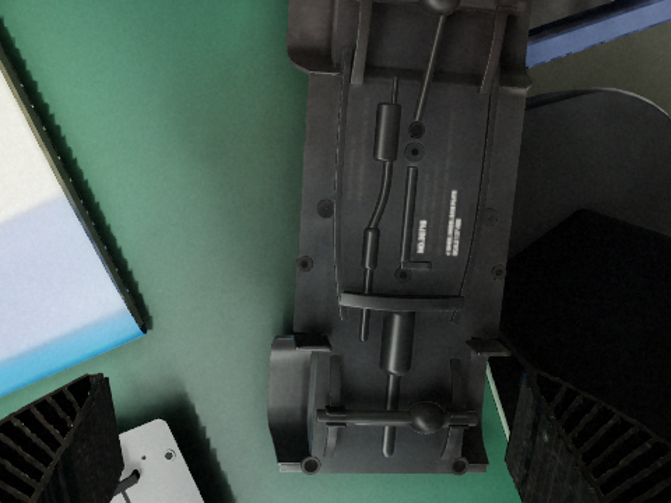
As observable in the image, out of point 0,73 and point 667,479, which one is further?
point 0,73

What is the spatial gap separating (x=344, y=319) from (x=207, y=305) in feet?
0.181

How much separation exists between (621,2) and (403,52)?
0.630 meters

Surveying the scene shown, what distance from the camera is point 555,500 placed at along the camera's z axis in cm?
12.2

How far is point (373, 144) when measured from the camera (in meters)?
0.191

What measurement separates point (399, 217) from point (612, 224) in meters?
0.487

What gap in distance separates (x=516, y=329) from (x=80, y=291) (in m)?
0.442

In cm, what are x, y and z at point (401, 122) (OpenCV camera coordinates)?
(2.0, -3.9, 19.1)

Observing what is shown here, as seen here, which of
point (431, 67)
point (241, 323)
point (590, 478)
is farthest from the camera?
point (241, 323)

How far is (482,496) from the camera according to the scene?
0.242 metres

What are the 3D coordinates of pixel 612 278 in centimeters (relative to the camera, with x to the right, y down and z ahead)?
(23.2, 2.3, 53.1)

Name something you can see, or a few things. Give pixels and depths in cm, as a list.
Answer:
- toy car chassis (417, 280): 20.0 cm

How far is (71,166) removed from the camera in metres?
0.211

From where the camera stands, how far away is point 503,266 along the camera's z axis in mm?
204

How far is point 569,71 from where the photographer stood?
93.4cm

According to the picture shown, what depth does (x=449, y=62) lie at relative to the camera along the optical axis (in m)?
0.194

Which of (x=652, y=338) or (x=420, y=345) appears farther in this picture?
(x=652, y=338)

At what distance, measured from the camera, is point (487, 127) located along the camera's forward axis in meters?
0.194
